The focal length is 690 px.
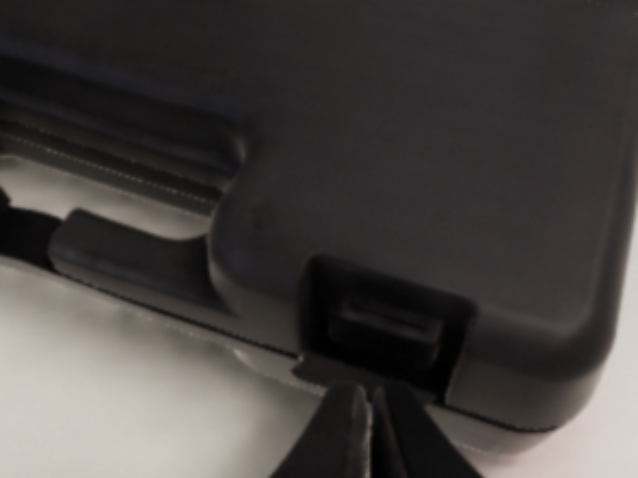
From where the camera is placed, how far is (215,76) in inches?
6.27

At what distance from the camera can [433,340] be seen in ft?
0.426

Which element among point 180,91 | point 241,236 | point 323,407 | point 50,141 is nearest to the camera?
point 323,407

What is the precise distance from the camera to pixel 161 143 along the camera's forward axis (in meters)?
0.175

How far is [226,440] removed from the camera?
169 millimetres

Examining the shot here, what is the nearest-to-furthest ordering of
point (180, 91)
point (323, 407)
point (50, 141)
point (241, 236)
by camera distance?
point (323, 407) < point (241, 236) < point (180, 91) < point (50, 141)

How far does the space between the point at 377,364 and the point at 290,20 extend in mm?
84

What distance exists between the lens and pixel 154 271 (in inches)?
5.94

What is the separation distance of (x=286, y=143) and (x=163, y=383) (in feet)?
0.242

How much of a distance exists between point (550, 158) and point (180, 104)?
0.085 m

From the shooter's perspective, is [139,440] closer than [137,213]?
Yes

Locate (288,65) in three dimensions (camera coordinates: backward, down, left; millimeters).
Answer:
(-158, -40, 7)

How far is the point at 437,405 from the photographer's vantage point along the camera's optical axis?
14.3 centimetres

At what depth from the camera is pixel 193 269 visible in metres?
0.151

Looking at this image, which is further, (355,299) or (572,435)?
(572,435)

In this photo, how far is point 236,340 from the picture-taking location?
0.508 feet

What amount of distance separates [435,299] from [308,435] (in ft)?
0.139

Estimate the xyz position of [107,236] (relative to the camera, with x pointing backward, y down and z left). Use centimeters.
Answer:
(-15.6, 0.0, 4.8)

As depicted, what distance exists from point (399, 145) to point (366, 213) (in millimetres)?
19

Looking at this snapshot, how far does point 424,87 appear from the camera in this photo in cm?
15.2

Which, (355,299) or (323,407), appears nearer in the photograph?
(323,407)

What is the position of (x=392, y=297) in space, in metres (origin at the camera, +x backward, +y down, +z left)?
(-0.132, 0.011, -0.014)

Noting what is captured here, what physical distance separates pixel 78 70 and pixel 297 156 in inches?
2.47
